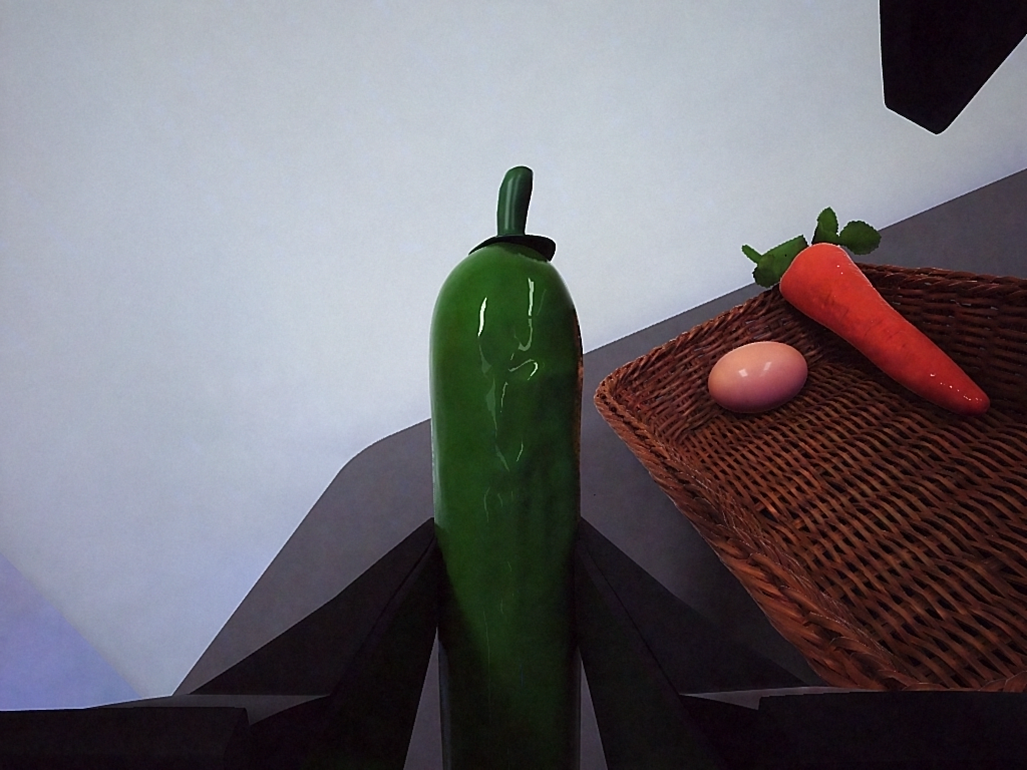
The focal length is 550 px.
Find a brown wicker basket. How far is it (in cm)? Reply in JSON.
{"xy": [798, 618], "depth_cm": 16.2}
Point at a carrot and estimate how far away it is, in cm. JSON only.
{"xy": [888, 342], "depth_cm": 28.9}
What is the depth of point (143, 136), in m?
0.613
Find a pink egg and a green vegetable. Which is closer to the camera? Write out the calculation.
Pink egg: at (729, 382), depth ~ 33.6 cm
Green vegetable: at (494, 519), depth ~ 9.8 cm
Comparison: 9.8 < 33.6
Closer: green vegetable
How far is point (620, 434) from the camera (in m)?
0.308
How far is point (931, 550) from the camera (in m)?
0.214
